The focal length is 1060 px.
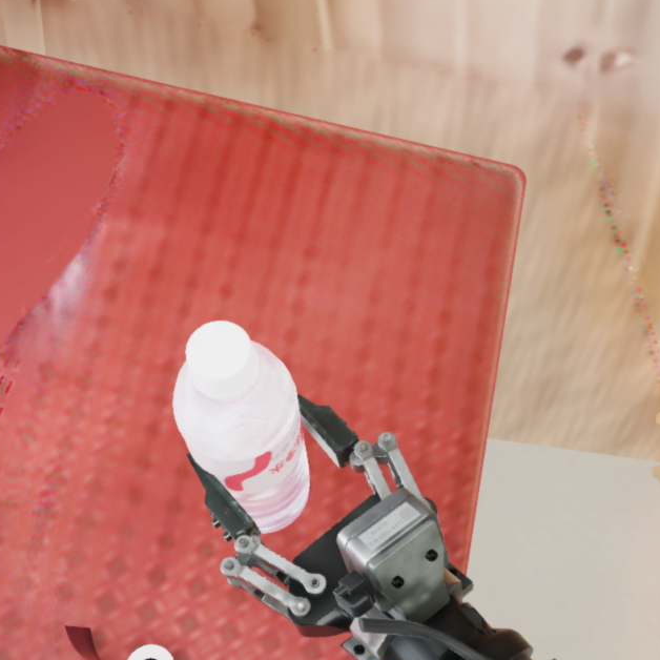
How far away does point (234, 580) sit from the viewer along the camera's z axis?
0.543 meters

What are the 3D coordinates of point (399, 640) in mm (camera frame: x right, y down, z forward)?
(33, 146, 490)

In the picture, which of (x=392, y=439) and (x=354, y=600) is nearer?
(x=354, y=600)

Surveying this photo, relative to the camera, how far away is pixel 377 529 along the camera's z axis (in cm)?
46.0

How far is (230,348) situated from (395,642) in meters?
0.159

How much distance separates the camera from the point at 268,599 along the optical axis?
54.3 centimetres

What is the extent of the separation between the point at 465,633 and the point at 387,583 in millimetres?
57

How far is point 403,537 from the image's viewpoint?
0.456 metres

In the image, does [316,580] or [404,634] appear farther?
[316,580]

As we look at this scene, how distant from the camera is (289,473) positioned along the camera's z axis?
581 mm

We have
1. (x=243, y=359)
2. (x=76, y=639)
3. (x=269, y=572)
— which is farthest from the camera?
(x=76, y=639)

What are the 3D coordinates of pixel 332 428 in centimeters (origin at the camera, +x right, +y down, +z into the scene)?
(0.1, 5.2, 56.5)

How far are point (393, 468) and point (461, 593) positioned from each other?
7.4 centimetres

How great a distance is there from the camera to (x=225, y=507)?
54.9 centimetres

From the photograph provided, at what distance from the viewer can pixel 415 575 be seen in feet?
1.535

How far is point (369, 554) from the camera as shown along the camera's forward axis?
0.451 m

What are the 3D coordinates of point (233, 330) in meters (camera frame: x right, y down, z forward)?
(-0.044, 0.000, 0.486)

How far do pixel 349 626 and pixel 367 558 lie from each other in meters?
0.078

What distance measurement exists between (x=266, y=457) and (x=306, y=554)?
0.053 metres

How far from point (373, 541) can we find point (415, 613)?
0.050m

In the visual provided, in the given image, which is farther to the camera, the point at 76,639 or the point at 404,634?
the point at 76,639

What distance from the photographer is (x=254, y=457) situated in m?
0.528

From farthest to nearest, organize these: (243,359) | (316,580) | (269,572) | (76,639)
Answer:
(76,639), (269,572), (316,580), (243,359)
